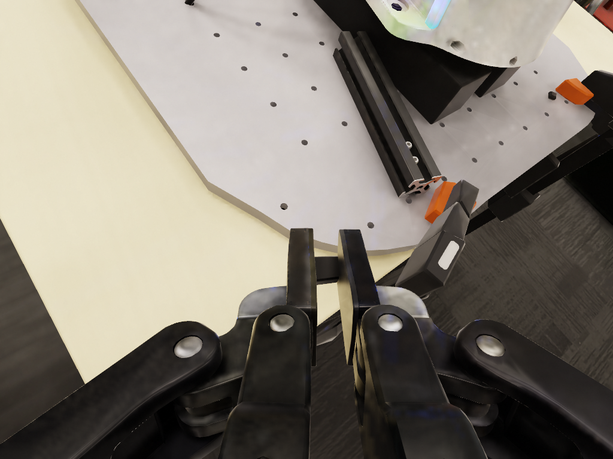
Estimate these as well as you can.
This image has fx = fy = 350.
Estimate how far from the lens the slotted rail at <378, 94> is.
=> 26.9 centimetres
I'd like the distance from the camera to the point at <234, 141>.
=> 25.0 centimetres
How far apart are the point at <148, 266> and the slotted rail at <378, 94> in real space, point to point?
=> 20.8 centimetres
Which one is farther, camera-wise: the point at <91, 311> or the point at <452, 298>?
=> the point at <452, 298>
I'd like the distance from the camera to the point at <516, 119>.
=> 33.6 centimetres
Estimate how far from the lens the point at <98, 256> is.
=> 20.8 centimetres
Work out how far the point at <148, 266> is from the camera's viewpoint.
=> 21.2 centimetres
